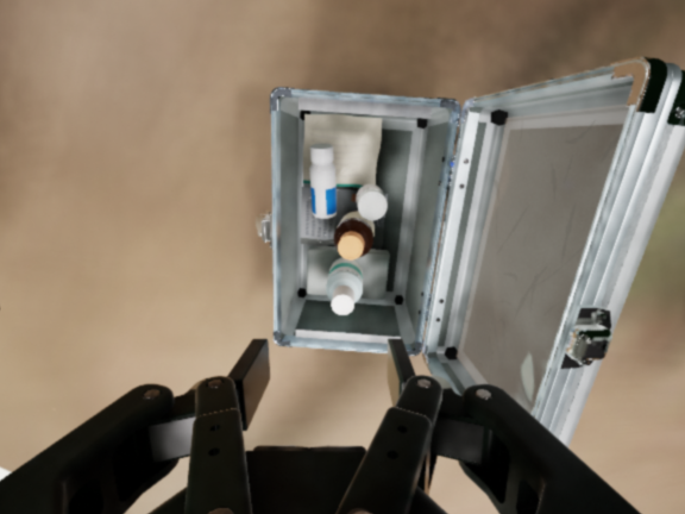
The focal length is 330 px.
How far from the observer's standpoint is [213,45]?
1.259ft

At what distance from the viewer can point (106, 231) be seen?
461 mm

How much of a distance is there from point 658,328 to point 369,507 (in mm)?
601

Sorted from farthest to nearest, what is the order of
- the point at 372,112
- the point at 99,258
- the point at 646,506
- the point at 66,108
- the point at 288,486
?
1. the point at 646,506
2. the point at 99,258
3. the point at 66,108
4. the point at 372,112
5. the point at 288,486

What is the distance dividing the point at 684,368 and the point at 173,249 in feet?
2.493

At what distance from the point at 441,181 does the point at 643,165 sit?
16.7 centimetres

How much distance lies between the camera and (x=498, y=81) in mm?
378

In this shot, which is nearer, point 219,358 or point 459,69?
point 459,69

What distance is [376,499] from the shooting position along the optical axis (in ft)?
0.209

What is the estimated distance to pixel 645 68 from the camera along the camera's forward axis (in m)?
0.130

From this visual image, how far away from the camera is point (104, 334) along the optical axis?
51.5cm

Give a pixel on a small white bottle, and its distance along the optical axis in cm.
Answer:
(372, 207), 36.7 cm

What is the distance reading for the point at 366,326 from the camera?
399 mm

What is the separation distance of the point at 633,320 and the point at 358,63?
505 millimetres

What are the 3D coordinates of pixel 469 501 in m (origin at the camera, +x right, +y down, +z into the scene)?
(0.230, 0.443, 0.589)

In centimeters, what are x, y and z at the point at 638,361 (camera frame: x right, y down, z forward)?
(43.7, 15.4, 48.0)

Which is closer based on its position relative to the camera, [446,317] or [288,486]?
[288,486]

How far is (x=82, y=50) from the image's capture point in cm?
39.3
